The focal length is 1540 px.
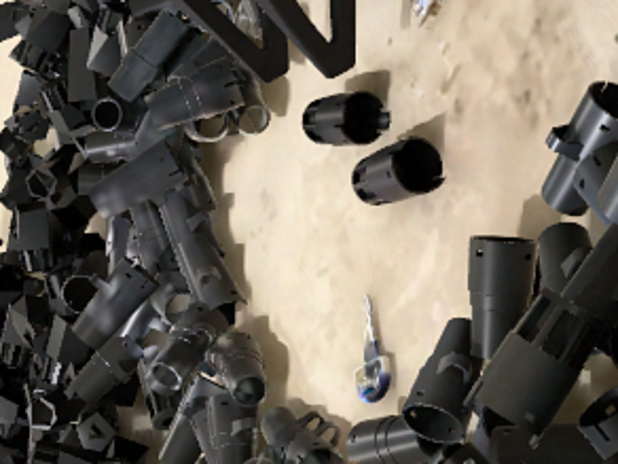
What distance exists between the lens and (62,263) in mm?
961

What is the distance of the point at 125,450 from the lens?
893mm

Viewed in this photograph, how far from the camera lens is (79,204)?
3.209 ft

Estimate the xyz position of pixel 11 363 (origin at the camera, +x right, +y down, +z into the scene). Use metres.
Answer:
(-0.198, 0.087, 1.012)

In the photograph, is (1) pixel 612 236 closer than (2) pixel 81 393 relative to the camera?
Yes

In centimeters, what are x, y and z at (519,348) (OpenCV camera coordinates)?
(6.1, 3.4, 45.2)

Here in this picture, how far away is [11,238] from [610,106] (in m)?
0.628

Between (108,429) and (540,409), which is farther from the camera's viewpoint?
(108,429)

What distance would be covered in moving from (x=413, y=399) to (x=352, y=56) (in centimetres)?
16.8

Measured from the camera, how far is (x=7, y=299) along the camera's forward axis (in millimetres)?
1036

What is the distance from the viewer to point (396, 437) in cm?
62.0

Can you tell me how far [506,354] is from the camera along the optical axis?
45.4cm

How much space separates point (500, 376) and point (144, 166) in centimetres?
36.8

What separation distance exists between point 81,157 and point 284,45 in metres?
0.258

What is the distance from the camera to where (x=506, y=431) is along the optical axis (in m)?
0.526

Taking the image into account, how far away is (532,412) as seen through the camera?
1.475 feet

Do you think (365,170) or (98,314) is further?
(98,314)
